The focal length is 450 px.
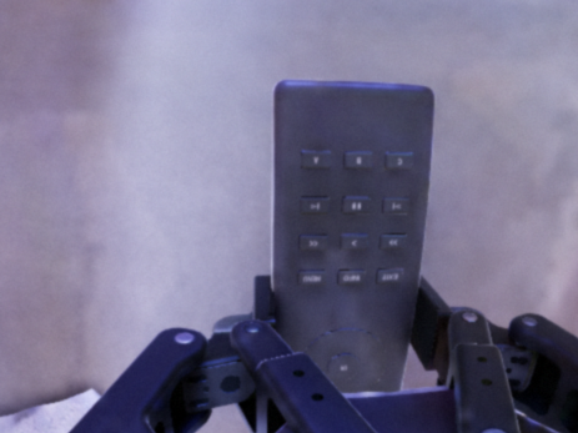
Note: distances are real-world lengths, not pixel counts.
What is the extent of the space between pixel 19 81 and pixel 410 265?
0.21m

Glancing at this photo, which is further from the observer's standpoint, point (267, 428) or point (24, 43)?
point (24, 43)

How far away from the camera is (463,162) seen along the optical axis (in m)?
0.22

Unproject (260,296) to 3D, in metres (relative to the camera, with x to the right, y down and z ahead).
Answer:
(-0.009, 0.026, 0.142)

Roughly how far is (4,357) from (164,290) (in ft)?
0.38

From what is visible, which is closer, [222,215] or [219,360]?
[219,360]

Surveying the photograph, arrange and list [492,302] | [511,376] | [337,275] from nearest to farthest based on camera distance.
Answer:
1. [511,376]
2. [337,275]
3. [492,302]

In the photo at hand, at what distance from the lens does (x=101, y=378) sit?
0.22 meters

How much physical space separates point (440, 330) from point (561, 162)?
164 mm

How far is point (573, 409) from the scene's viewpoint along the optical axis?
0.332ft

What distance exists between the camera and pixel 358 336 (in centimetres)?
14.9

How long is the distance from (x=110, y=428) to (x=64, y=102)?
17.9 centimetres

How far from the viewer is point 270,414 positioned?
0.311 ft

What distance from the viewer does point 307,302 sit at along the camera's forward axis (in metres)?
0.14

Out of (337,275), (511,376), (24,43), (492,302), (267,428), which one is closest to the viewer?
(267,428)

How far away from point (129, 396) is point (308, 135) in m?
0.09

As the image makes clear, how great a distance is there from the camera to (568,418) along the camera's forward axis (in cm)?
10.0

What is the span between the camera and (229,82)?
0.21 metres

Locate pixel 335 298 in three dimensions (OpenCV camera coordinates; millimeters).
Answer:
(15, 27, 145)

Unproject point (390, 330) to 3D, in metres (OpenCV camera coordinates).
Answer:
(0.036, 0.040, 0.150)

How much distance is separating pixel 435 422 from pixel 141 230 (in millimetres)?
166

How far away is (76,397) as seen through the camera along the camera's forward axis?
21.3 cm

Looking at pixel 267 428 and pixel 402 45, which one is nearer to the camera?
pixel 267 428
